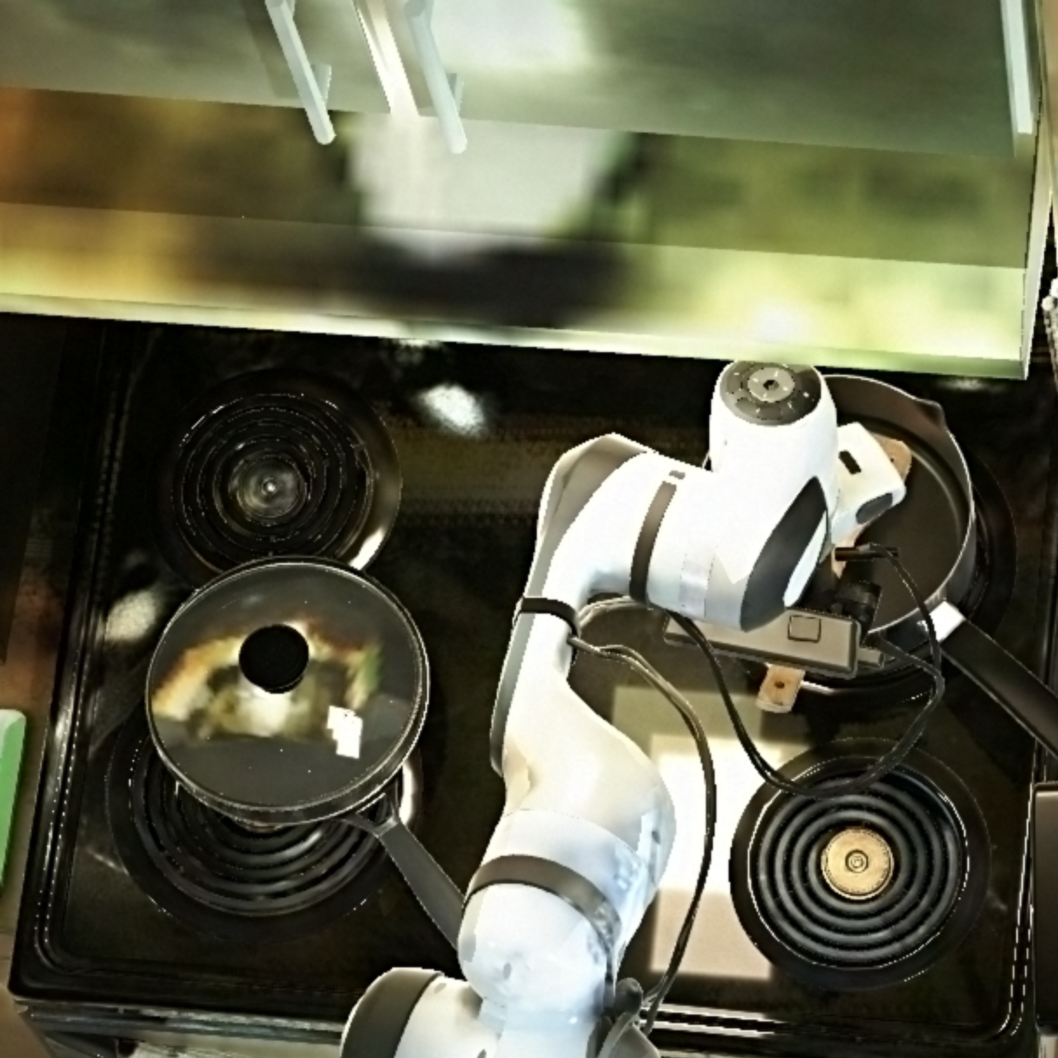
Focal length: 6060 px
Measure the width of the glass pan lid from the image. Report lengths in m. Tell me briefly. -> Best guess: 0.20 m.
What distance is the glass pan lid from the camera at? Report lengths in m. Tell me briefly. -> Maybe 4.40 m.
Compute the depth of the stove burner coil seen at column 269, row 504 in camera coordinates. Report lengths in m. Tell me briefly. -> It's roughly 4.55 m from the lens.
